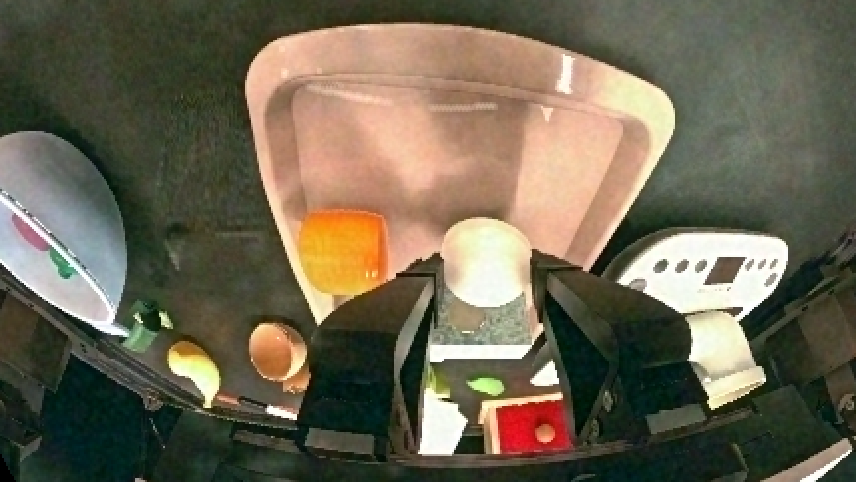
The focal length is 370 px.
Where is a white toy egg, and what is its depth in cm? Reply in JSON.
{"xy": [472, 249], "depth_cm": 13.0}
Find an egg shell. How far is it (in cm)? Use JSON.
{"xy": [287, 349], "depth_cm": 24.6}
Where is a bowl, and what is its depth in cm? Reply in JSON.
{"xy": [80, 206], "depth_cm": 9.0}
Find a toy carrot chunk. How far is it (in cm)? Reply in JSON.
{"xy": [351, 243], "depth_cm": 12.9}
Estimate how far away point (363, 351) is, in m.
0.07
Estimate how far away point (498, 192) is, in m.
0.15
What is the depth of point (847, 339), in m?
0.22
